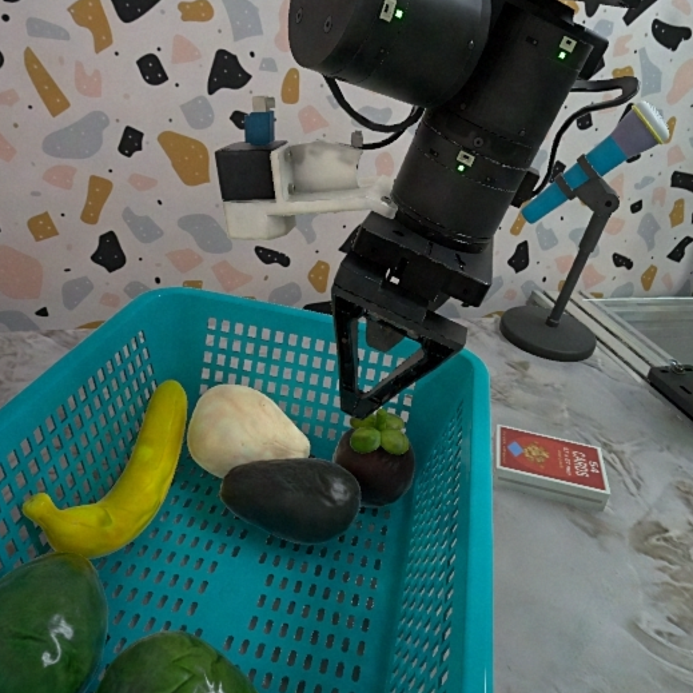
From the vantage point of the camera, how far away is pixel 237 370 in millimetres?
497

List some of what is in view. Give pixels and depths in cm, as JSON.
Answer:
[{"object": "yellow banana", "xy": [130, 494], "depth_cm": 40.4}, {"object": "dark avocado", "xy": [321, 498], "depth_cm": 39.9}, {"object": "blue plastic basket", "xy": [465, 399], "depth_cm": 42.8}]

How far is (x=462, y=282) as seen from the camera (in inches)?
10.88

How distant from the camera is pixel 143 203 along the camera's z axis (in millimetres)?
655

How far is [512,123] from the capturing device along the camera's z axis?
26.4 cm

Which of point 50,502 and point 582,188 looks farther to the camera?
point 582,188

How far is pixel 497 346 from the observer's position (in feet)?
2.301

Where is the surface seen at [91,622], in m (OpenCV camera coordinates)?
(-0.119, 0.129, 0.313)

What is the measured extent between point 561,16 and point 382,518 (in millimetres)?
332

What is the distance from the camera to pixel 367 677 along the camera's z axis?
35.1cm

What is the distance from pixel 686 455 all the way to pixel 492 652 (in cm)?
40.2

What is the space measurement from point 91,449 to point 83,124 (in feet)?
1.135

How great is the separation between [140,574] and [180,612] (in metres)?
0.037

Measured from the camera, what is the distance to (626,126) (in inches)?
23.41

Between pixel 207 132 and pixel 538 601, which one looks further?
pixel 207 132

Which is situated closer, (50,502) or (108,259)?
(50,502)

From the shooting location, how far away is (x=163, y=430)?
44.6 centimetres

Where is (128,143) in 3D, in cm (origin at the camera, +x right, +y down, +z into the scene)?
(-21.1, -19.8, 62.3)
